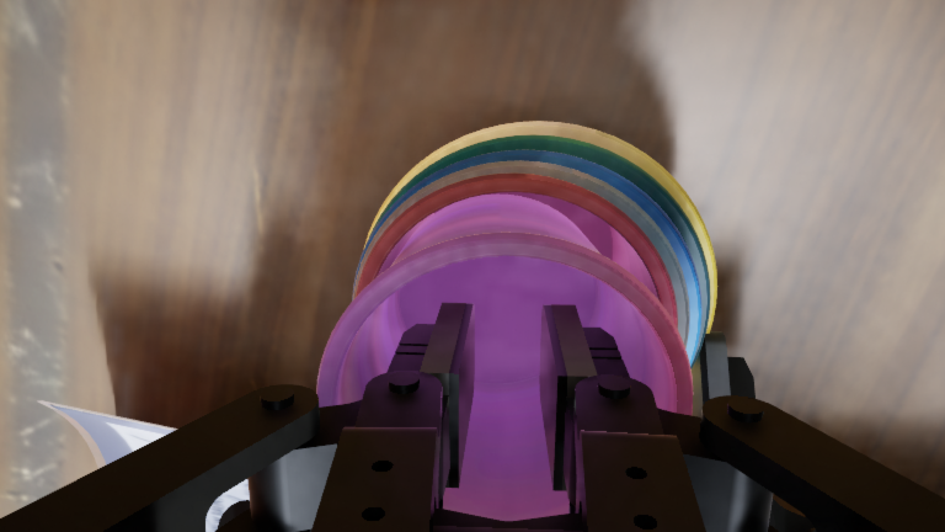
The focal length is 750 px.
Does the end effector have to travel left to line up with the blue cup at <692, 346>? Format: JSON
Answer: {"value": false}
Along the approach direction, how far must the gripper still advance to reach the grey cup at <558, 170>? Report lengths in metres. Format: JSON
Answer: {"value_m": 0.011}
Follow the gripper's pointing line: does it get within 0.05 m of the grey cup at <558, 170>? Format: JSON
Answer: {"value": true}
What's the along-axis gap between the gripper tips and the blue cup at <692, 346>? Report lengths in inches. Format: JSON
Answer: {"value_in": 0.6}
